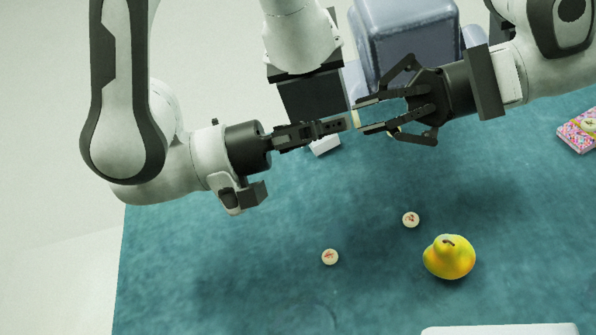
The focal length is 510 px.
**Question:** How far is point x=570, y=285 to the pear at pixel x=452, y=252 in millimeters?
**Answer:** 173 mm

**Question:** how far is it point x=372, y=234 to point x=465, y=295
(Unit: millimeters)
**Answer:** 173 mm

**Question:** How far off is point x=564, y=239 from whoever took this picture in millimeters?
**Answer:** 748 mm

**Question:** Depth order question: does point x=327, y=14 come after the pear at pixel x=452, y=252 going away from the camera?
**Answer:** yes

